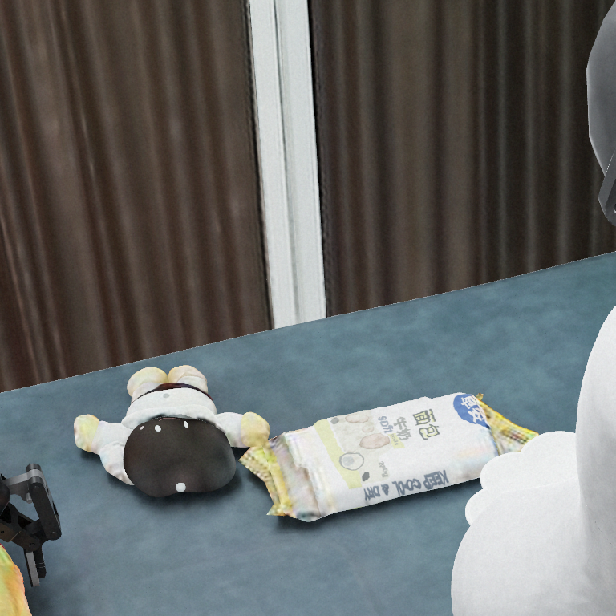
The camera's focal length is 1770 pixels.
* **front-most of the surface at x=424, y=280, the surface at x=605, y=357:** surface at x=605, y=357
* **front-most of the surface at x=230, y=516, the surface at x=545, y=111:** surface at x=230, y=516
* **measured depth of the surface at x=451, y=127 (m):** 1.80
* **the surface at x=10, y=60 depth (m):** 1.64
* **depth reading for the surface at x=471, y=70 (m):** 1.77
* **the surface at x=451, y=127 ↔ the surface at x=10, y=60 distance (m):** 0.45
